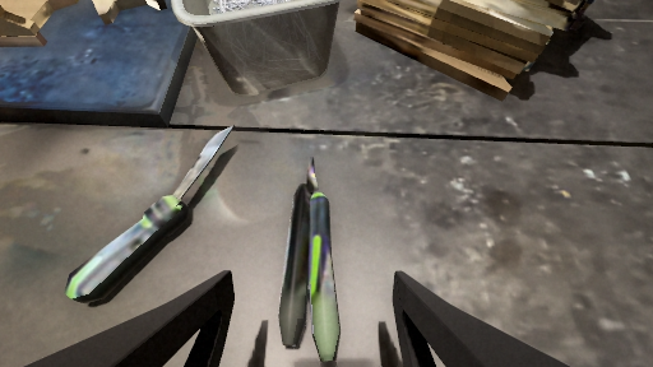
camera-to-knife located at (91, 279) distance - 174 mm
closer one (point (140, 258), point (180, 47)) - Point (140, 258)
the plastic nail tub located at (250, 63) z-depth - 244 mm
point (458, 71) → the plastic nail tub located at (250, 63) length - 177 mm
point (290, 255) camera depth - 183 mm
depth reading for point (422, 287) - 98 mm
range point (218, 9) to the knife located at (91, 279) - 281 mm
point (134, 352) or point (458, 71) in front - Point (134, 352)
